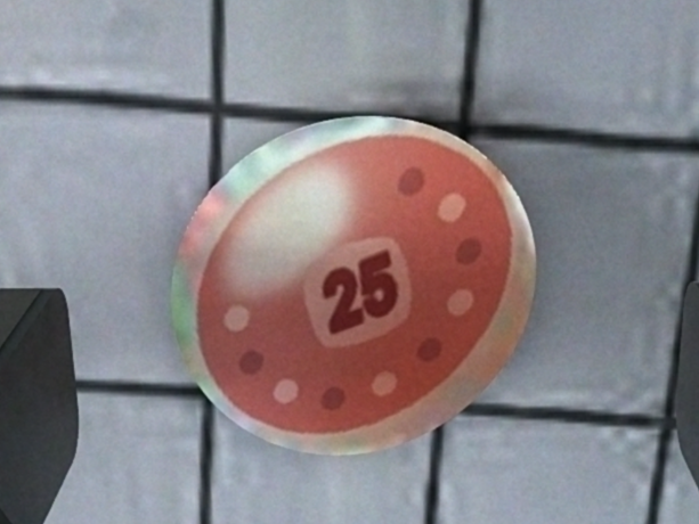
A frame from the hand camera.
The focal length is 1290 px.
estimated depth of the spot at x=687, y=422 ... 15.0 centimetres
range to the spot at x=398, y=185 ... 16.8 centimetres
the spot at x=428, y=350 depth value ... 17.6 centimetres
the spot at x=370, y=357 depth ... 17.6 centimetres
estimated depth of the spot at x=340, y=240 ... 17.0 centimetres
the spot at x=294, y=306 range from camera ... 17.4 centimetres
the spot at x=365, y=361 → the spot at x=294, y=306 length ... 1.3 centimetres
